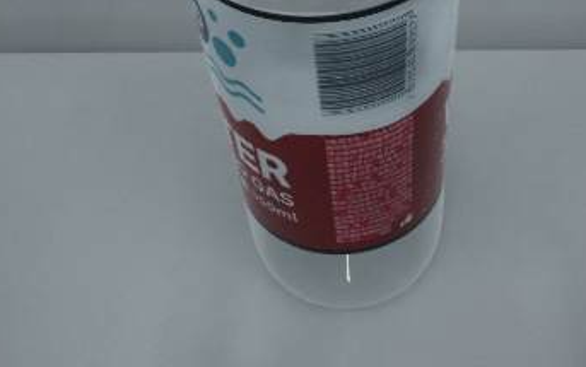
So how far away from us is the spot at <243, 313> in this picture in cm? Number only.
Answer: 27.3
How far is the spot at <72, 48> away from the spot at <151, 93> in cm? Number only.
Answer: 6.8
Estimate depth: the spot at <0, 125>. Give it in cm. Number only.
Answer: 33.2
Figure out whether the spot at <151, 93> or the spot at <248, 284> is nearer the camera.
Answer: spot at <248, 284>
